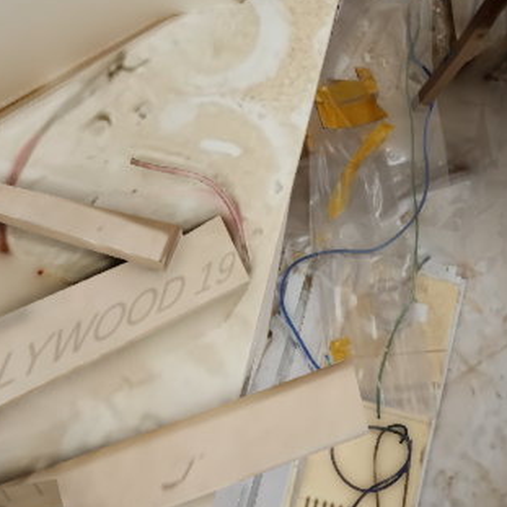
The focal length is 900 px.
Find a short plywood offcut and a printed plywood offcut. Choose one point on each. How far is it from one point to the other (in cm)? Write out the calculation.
Short plywood offcut: at (79, 217), depth ≈ 59.1 cm
Printed plywood offcut: at (83, 331), depth ≈ 57.9 cm
Gap in the image plane ≈ 7.2 cm
Depth gap = 59.1 - 57.9 = 1.2 cm
Total distance = √(gap in the image plane² + depth gap²) = √(7.2² + 1.2²) = 7.3 cm
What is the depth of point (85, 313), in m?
0.58
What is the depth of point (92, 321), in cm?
58.1
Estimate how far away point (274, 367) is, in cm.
183.6
